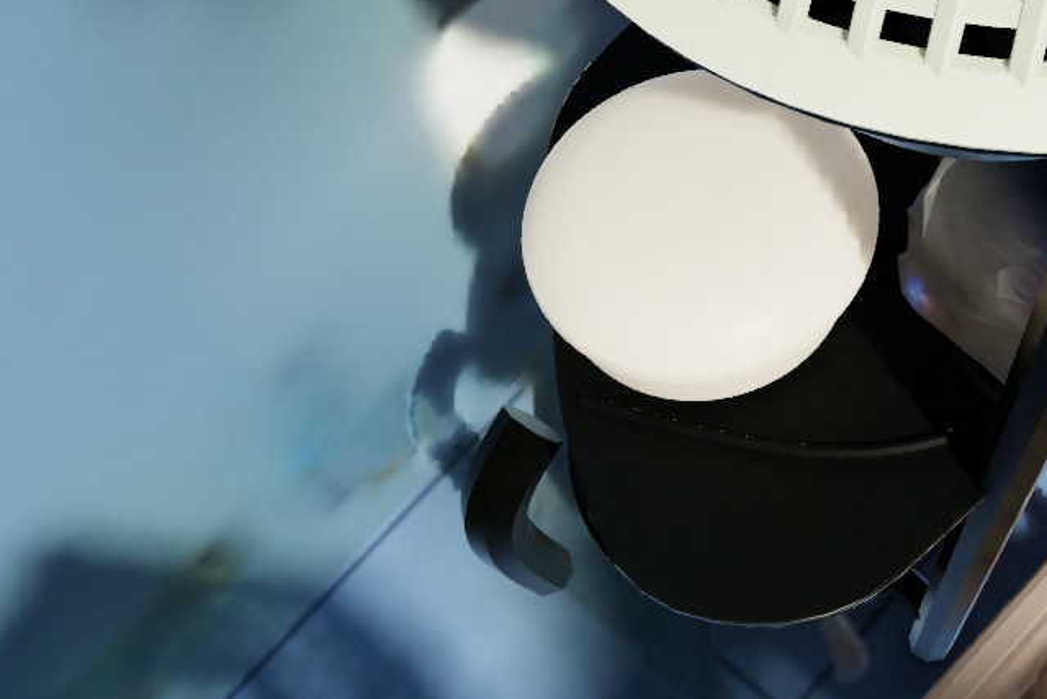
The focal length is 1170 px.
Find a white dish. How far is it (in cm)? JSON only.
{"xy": [666, 288], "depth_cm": 31.4}
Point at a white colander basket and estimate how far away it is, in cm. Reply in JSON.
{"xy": [1013, 118], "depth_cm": 16.0}
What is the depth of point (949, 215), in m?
0.319
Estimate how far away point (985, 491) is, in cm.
32.6
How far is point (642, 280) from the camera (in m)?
0.317
